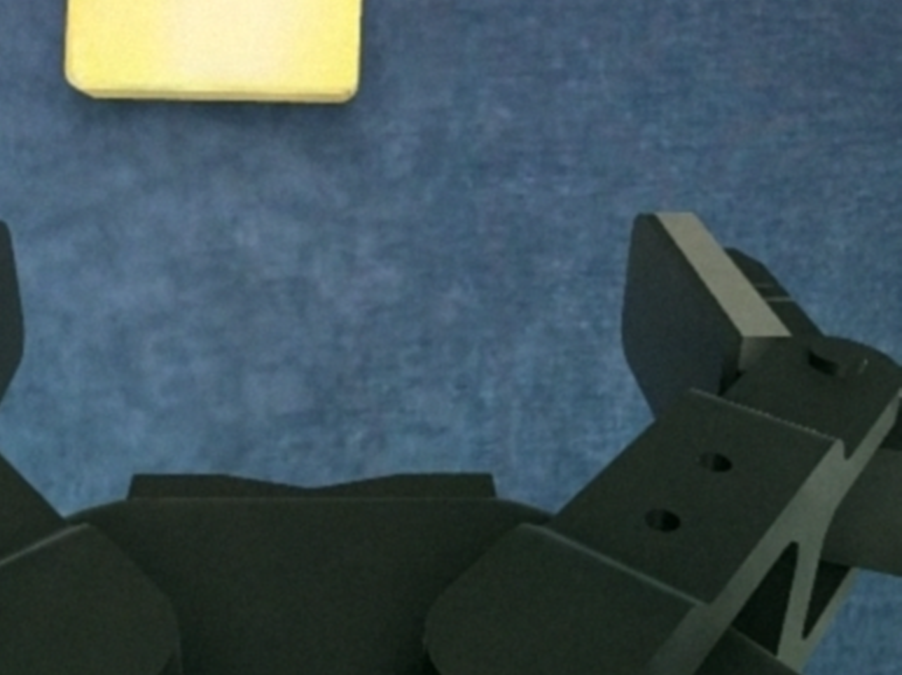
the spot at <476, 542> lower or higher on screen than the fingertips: lower
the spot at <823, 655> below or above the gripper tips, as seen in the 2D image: below
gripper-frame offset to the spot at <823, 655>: 20 centimeters right; 25 centimeters down; 18 centimeters forward
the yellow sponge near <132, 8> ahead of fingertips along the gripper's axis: 27 centimeters
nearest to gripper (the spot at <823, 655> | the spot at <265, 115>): the spot at <265, 115>
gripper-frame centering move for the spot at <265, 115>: 2 centimeters left; 6 centimeters down
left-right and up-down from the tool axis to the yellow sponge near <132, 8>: 7 centimeters left; 2 centimeters down
